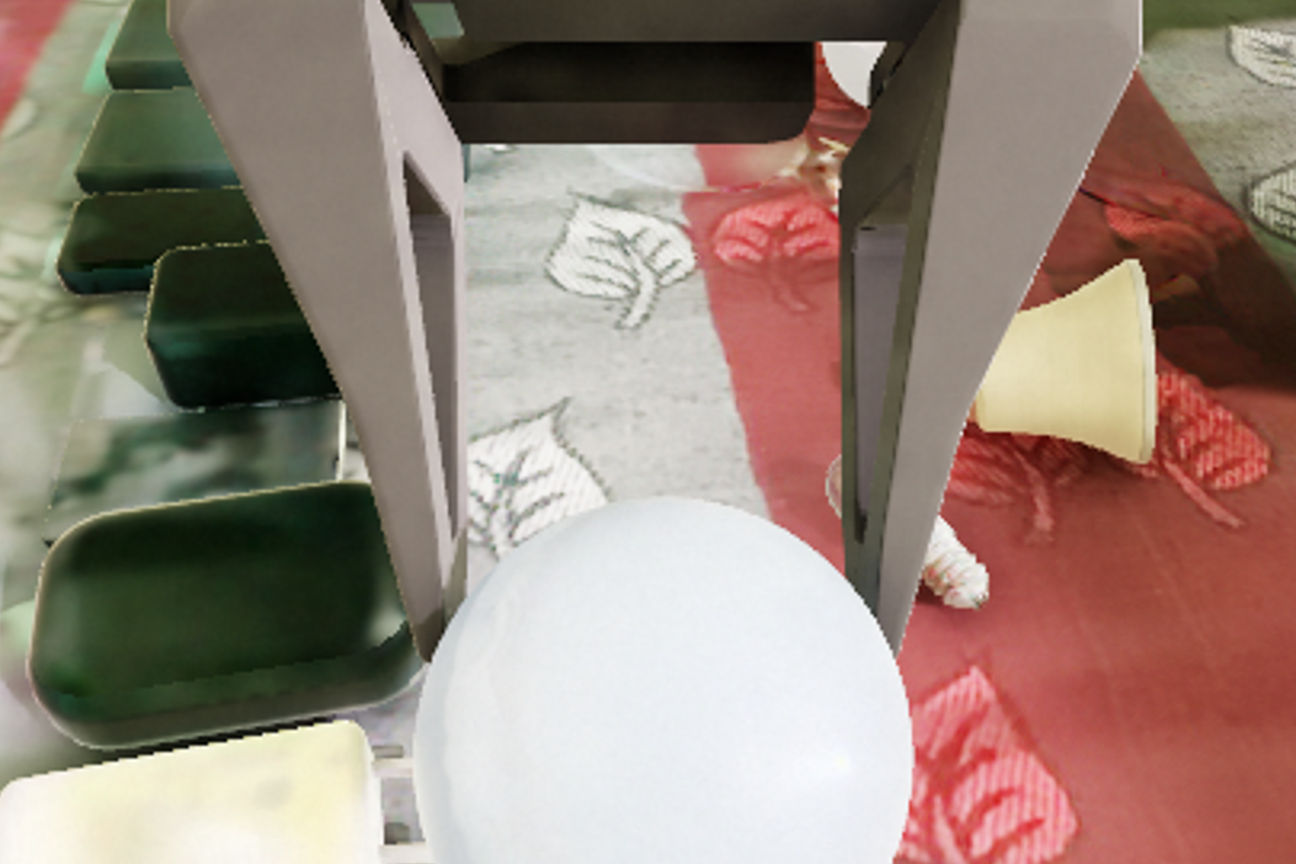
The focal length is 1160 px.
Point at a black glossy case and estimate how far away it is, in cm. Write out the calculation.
Pixel: (280, 596)
Opposite edges: (199, 499), (237, 729)
Span in pixels = √((237 - 199)² + (729 - 499)²) = 233 px
Physical span ≈ 5.6 cm
Distance from the camera = focal length × physical span / span in pixels = 1160 × 5.6 / 233 = 27.9 cm
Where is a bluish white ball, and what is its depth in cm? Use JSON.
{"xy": [664, 811], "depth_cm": 11.2}
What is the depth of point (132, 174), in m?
0.400
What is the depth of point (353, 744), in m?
0.244
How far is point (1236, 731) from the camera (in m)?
0.278
